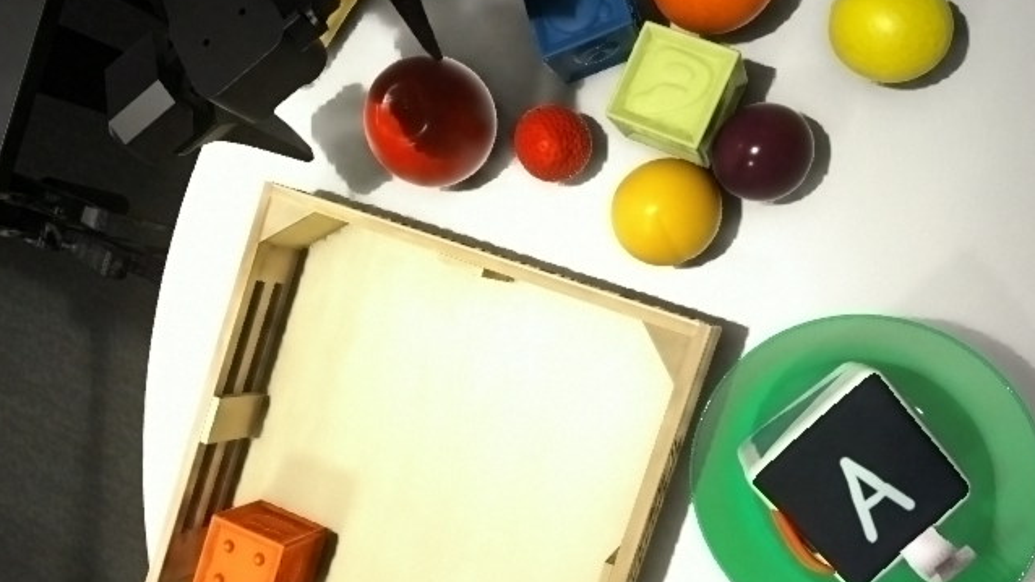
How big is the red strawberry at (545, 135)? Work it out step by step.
True span: about 4.5 cm
Endpoints: (524, 115), (580, 170)
Apparent span = sqrt((580 - 524)^2 + (170 - 115)^2) = 78 px
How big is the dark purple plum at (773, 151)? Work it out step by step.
True span: about 5.2 cm
Endpoints: (712, 151), (813, 151)
Apparent span = 813 - 712 = 101 px
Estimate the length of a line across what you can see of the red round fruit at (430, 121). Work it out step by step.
True span: about 7.7 cm
Endpoints: (363, 121), (496, 121)
Apparent span = 496 - 363 = 133 px
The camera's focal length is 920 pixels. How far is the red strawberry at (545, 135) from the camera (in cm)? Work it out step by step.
Depth = focal length * true span / apparent span = 920 * 4.5 / 78 = 53.1 cm
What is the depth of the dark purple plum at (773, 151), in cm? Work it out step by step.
Depth = focal length * true span / apparent span = 920 * 5.2 / 101 = 47.4 cm
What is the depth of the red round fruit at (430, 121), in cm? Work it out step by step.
Depth = focal length * true span / apparent span = 920 * 7.7 / 133 = 53.3 cm
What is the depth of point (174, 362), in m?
0.641
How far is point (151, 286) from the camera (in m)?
1.537
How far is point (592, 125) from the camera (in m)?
0.551
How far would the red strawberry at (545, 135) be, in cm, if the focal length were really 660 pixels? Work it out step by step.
Depth = focal length * true span / apparent span = 660 * 4.5 / 78 = 38.1 cm
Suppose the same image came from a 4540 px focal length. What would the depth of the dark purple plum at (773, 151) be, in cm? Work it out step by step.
Depth = focal length * true span / apparent span = 4540 * 5.2 / 101 = 233.7 cm
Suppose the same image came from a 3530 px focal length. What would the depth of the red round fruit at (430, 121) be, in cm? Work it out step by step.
Depth = focal length * true span / apparent span = 3530 * 7.7 / 133 = 204.4 cm
